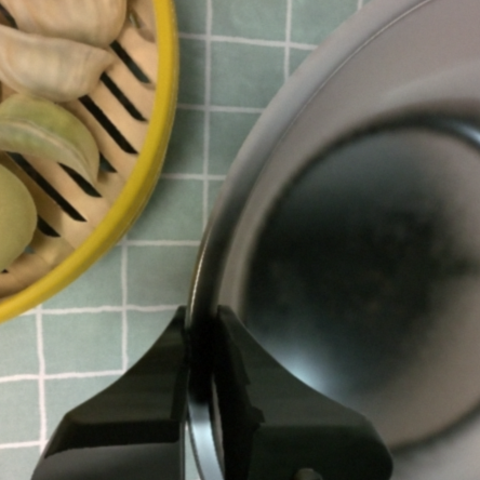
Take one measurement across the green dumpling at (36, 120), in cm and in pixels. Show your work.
Physical size ≈ 2.6 cm
Edges: (27, 154), (43, 98)
Size in pixels = √((43 − 27)² + (154 − 98)²) = 58 px
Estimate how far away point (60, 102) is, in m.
0.14
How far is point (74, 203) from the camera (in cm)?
14.7
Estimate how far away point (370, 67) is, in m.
0.14
